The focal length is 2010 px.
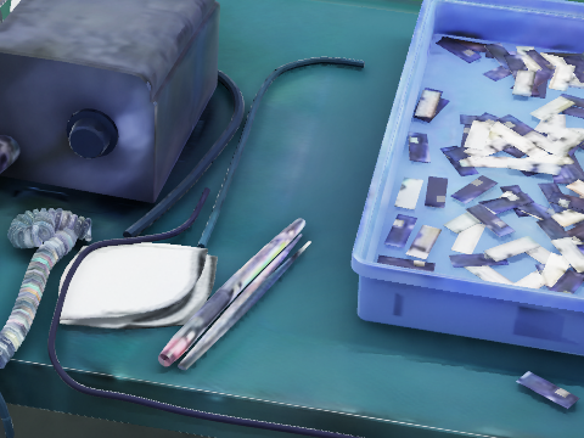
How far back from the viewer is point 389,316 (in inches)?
44.60

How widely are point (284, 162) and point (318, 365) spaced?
0.204 metres

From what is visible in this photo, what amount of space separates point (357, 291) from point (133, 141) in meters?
0.162

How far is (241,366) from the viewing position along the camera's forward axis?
1.100m

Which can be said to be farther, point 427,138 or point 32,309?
point 427,138

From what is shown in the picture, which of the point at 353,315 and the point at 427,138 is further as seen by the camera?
the point at 427,138

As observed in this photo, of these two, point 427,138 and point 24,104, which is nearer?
point 24,104

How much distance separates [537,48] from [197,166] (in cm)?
28.0

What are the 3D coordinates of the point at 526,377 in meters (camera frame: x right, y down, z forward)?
(0.128, 0.087, 1.101)

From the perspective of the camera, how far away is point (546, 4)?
4.511ft

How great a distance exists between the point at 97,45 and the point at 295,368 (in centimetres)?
23.8

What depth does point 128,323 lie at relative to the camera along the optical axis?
44.24 inches

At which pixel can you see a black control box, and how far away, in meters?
(73, 62), 1.176 meters

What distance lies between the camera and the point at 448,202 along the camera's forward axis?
4.024 ft

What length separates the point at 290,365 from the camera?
1.103m

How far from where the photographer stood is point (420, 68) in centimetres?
132.9

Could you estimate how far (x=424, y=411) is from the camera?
1078mm

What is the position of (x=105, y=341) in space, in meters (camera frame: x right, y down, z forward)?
(-0.103, 0.068, 1.111)
